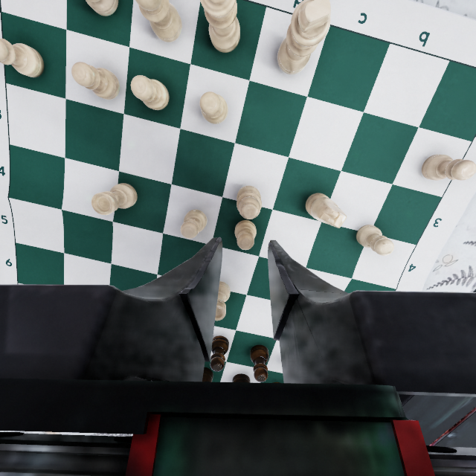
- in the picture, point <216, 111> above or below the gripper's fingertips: above
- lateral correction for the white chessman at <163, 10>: 4 centimeters left
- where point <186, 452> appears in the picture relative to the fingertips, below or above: below
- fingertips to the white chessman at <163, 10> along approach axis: 8 centimeters
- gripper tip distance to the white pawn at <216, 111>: 7 centimeters
